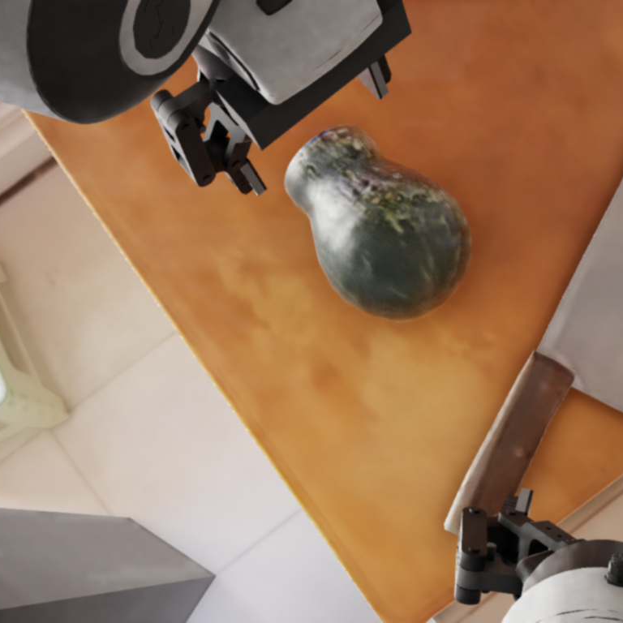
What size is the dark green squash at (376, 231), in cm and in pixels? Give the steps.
Real span ≈ 13.4 cm
Endpoints: (287, 167), (457, 289)
Span in the image = √((457 - 287)² + (289 - 167)²) = 209 px
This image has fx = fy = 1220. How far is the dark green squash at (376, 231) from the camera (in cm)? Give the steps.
Distance = focal length · real span / span in the image = 1220 · 13.4 / 209 = 78.2 cm
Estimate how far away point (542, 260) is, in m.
0.821
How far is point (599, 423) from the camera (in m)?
0.800
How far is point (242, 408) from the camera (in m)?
0.808
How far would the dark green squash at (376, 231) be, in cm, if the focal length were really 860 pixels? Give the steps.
Distance = focal length · real span / span in the image = 860 · 13.4 / 209 = 55.1 cm
